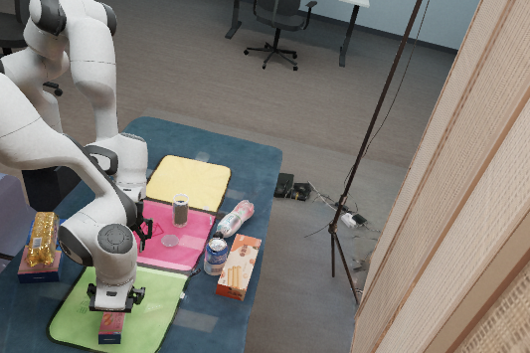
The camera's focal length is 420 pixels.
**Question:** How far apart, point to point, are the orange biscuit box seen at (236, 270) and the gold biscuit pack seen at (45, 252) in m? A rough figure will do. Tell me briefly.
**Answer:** About 0.5 m, straight-line.

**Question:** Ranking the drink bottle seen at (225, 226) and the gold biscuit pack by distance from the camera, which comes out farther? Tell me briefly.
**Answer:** The drink bottle is the more distant one.

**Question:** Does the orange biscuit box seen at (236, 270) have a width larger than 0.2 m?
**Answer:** Nope

